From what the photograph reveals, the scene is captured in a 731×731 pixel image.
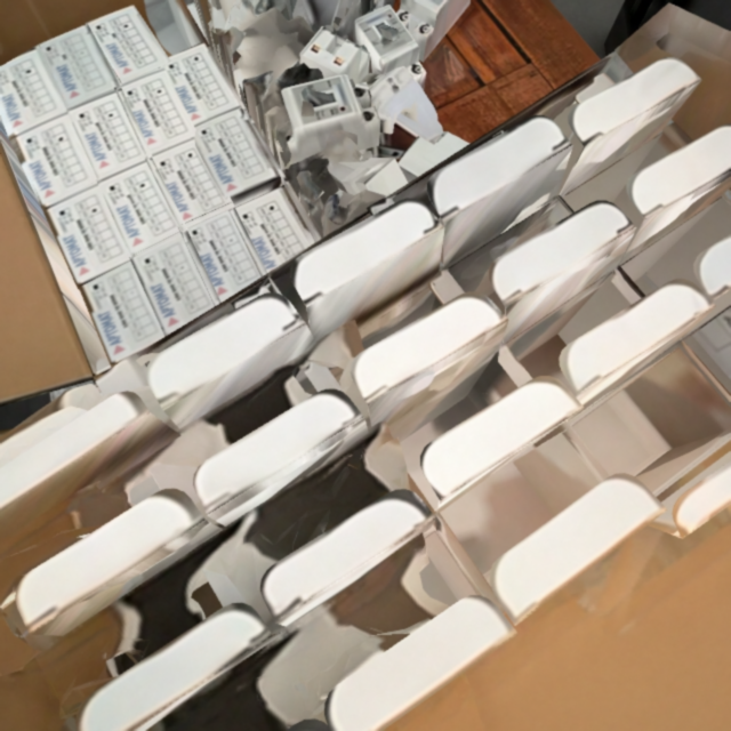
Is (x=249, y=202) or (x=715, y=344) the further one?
(x=249, y=202)

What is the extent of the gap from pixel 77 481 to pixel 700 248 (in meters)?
0.265

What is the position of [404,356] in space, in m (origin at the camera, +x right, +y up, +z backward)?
(0.013, 0.003, -0.201)

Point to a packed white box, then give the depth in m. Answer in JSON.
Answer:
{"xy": [198, 185], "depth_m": 0.383}

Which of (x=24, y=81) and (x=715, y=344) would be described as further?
(x=24, y=81)

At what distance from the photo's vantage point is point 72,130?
393 mm

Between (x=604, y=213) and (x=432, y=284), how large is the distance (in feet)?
0.206

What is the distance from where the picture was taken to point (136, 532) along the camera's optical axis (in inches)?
7.21

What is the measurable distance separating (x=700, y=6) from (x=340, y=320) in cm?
72.1

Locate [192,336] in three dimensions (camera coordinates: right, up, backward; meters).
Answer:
(-0.055, 0.009, -0.200)

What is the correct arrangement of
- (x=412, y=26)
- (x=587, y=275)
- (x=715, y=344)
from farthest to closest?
1. (x=412, y=26)
2. (x=715, y=344)
3. (x=587, y=275)

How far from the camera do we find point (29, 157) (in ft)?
1.277

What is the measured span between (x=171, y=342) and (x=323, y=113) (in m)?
0.233

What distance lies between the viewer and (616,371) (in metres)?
0.202

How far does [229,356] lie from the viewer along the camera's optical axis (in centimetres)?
20.1

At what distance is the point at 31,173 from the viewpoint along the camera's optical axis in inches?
15.22

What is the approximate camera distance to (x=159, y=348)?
235 mm

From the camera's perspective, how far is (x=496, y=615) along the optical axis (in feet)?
0.586

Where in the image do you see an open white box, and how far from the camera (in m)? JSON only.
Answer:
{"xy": [103, 428], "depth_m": 0.185}
